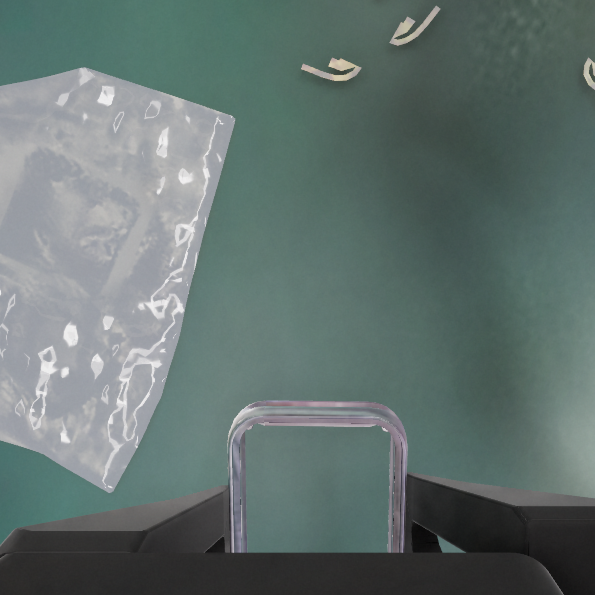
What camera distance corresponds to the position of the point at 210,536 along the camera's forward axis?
0.124 meters

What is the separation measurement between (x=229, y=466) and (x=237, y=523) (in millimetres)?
15

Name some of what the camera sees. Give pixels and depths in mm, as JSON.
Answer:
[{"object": "bent cream strip", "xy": [590, 82], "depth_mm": 200}]

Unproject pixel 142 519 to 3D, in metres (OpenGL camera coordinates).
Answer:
(-0.023, -0.033, -0.092)

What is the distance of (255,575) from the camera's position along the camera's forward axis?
0.074 m

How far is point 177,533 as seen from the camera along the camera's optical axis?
0.098 metres

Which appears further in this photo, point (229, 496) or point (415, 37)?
point (415, 37)

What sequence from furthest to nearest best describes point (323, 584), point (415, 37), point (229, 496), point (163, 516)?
point (415, 37) → point (229, 496) → point (163, 516) → point (323, 584)

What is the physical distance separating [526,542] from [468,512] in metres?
0.022

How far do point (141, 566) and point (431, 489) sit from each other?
0.066 meters

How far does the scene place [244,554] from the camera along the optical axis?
0.251ft

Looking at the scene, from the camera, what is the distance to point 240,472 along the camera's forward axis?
0.503 ft

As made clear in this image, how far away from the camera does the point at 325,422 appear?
145mm

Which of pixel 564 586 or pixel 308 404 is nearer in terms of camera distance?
pixel 564 586

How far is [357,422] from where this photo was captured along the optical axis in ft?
0.474

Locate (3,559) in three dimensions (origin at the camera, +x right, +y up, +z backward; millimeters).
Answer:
(-35, -32, -76)

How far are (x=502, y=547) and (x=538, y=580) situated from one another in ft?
0.050

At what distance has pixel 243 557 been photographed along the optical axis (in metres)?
0.076
